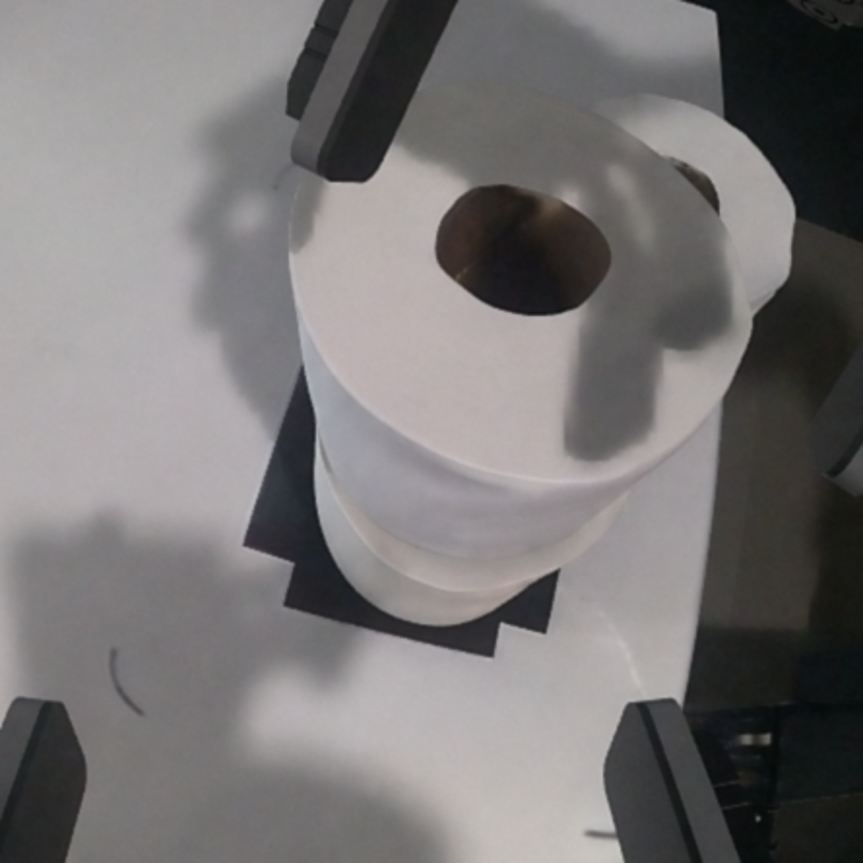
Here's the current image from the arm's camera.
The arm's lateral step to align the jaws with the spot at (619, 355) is 67 mm to the right.
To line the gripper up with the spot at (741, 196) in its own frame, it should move 193 mm to the right and 33 mm up.
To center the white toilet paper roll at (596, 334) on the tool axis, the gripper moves 62 mm to the right and 27 mm up.
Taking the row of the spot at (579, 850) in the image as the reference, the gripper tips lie above it.
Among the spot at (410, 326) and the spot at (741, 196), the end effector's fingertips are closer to the spot at (410, 326).
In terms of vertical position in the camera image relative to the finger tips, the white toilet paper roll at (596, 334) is further up.
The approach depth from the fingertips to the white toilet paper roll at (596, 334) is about 91 mm.
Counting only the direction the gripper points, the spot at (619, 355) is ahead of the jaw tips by 87 mm.
